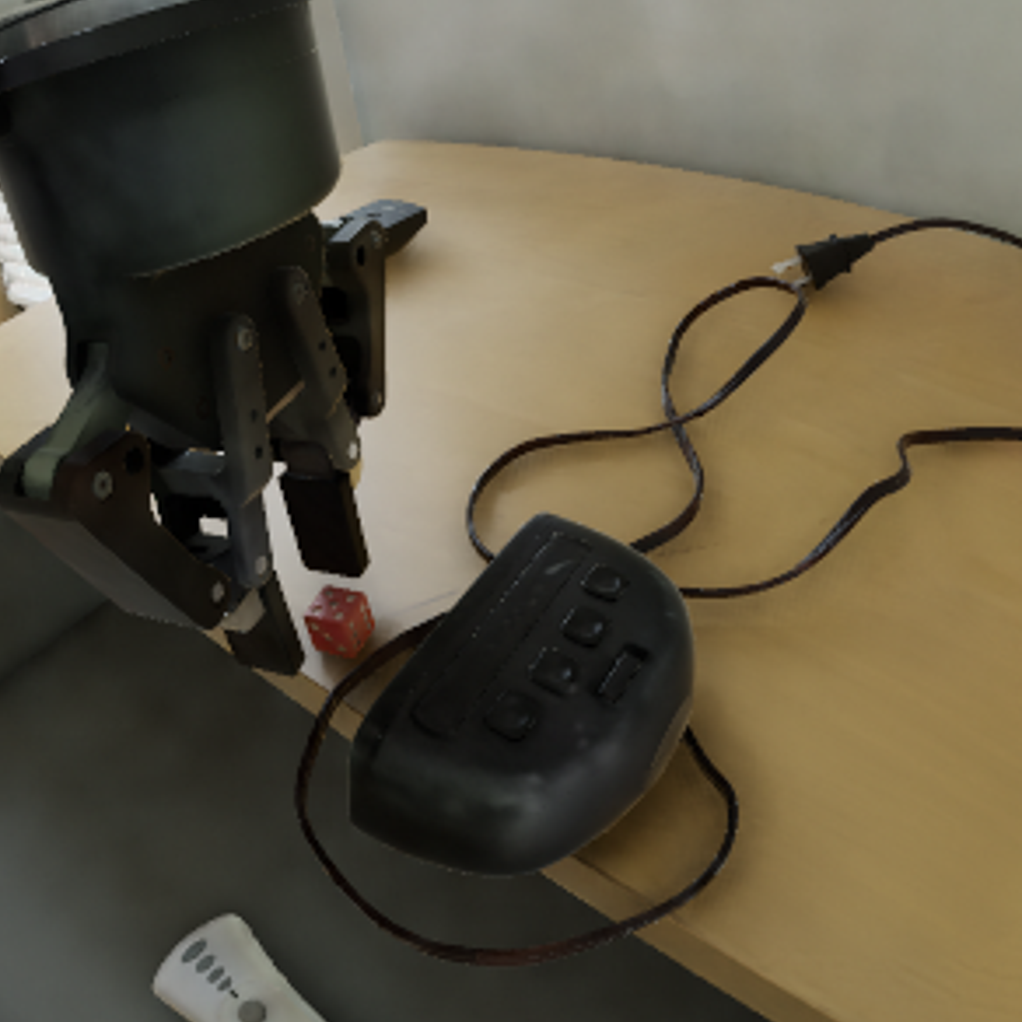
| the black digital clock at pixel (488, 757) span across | 0.06 meters |
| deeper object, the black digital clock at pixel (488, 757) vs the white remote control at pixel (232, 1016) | the white remote control |
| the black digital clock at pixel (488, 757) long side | 0.09 meters |
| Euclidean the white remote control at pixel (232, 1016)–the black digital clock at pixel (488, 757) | 0.28 meters |
